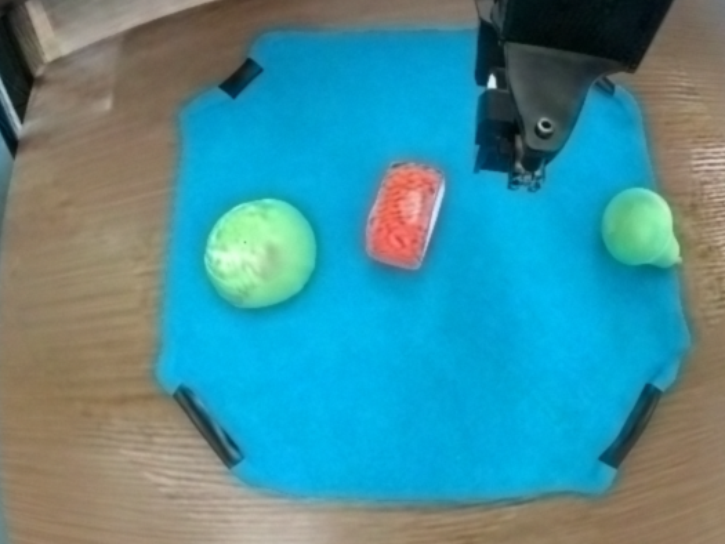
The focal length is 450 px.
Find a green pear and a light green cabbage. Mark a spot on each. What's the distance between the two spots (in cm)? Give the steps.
Green pear: pixel (626, 229), depth ~ 19.3 cm
Light green cabbage: pixel (289, 265), depth ~ 23.1 cm
Offset in the image plane ~ 16.8 cm
Depth offset = 23.1 - 19.3 = 3.8 cm
Total distance = sqrt(offset in the image plane**2 + depth offset**2) = sqrt(16.8**2 + 3.8**2) = 17.2 cm
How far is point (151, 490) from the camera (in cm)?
23.7
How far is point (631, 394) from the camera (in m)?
0.204
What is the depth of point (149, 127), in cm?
29.3
